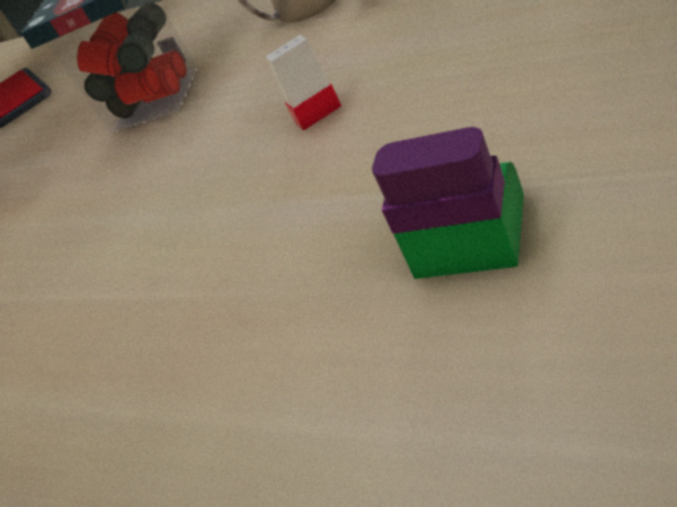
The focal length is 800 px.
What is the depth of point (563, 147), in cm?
50.8
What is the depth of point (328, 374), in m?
0.445
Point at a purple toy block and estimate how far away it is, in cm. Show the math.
Location: (422, 198)
Opposite edges: (382, 192), (500, 169)
Apparent size = sqrt((500 - 382)^2 + (192 - 169)^2) = 120 px
Real size: about 6.5 cm
Depth = focal length * real size / apparent size = 800 * 6.5 / 120 = 43.3 cm
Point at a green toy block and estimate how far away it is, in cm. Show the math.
Location: (464, 244)
Opposite edges: (414, 278), (523, 204)
Apparent size = sqrt((523 - 414)^2 + (278 - 204)^2) = 132 px
Real size: about 7.9 cm
Depth = focal length * real size / apparent size = 800 * 7.9 / 132 = 47.9 cm
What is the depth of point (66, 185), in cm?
75.0
